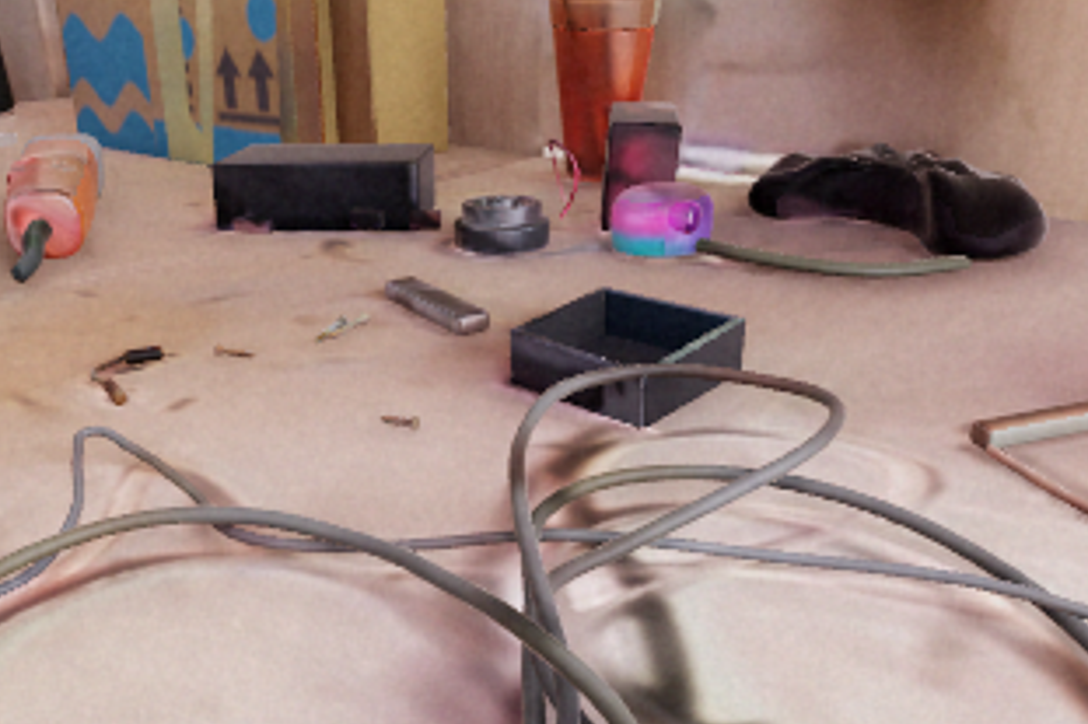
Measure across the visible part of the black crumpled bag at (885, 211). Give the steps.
Physical span ≈ 18.1 cm
Edge pixels: (753, 211), (1041, 211)
Span in pixels = 1041 - 753 = 288 px
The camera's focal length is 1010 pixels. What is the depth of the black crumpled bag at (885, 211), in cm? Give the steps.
Distance from the camera = focal length · physical span / span in pixels = 1010 · 18.1 / 288 = 63.5 cm
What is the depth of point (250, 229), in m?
0.715
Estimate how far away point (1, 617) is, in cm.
29.7
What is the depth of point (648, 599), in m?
0.296
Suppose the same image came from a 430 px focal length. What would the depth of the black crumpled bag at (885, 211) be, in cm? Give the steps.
Distance from the camera = focal length · physical span / span in pixels = 430 · 18.1 / 288 = 27.0 cm
